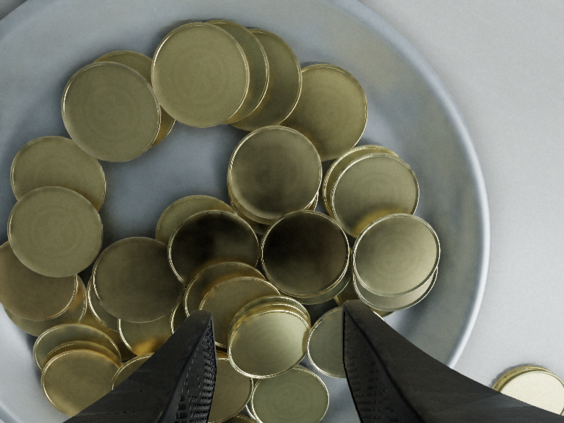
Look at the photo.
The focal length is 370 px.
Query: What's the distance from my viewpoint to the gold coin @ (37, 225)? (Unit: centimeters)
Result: The camera is 13.6 centimeters from the gold coin @ (37, 225).
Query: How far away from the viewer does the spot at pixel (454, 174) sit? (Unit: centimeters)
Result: The depth is 13.2 centimeters.
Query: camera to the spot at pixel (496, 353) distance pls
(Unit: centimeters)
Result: The depth is 16.4 centimeters.
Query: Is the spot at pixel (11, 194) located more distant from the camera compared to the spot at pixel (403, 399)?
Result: yep
